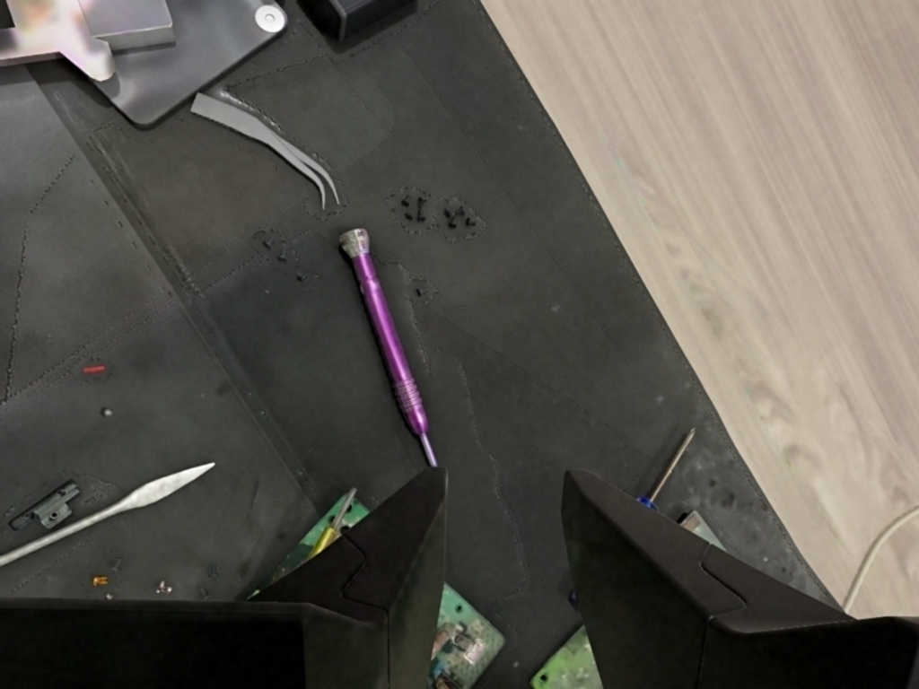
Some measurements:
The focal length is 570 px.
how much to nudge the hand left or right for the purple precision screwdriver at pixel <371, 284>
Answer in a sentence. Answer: The side-to-side move that centers the gripper on the purple precision screwdriver at pixel <371, 284> is 5.0 centimeters to the left.
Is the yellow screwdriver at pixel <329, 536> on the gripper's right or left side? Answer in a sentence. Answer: To grasp the yellow screwdriver at pixel <329, 536>, the jaws have to slide left.
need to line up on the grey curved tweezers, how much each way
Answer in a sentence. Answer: Lining up the fingers on the grey curved tweezers means moving them 12.2 centimeters to the left and 9.2 centimeters up.
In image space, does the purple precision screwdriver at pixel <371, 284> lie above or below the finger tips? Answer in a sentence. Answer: The purple precision screwdriver at pixel <371, 284> appears above the finger tips in the picture.
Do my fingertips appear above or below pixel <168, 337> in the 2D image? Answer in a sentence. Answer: The fingertips appear below pixel <168, 337> in the 2D image.
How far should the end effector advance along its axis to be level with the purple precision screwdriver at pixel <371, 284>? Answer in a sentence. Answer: The forward distance from the fingertips along the gripper's axis to the purple precision screwdriver at pixel <371, 284> is 15.9 centimeters.
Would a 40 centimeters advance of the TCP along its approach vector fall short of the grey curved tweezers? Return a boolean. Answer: false
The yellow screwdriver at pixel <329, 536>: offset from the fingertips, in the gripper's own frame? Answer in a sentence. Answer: The TCP reaches the yellow screwdriver at pixel <329, 536> after a tool-frame translation of 6.1 centimeters to the left, 7.6 centimeters down and 10.2 centimeters forward.
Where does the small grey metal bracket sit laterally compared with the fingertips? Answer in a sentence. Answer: Lining my fingers up with the small grey metal bracket takes a sideways move of 16.7 centimeters to the left.
